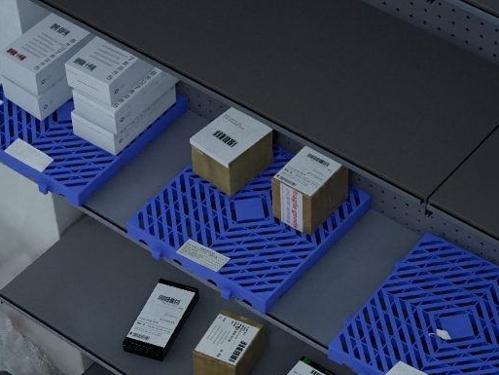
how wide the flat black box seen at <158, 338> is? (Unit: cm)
The true width of the flat black box seen at <158, 338> is 9 centimeters.
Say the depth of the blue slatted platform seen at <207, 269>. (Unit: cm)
Judging by eye, the blue slatted platform seen at <207, 269> is 327 centimeters from the camera.
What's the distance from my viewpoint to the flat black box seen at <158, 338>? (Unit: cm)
The depth at the flat black box seen at <158, 338> is 377 centimeters.
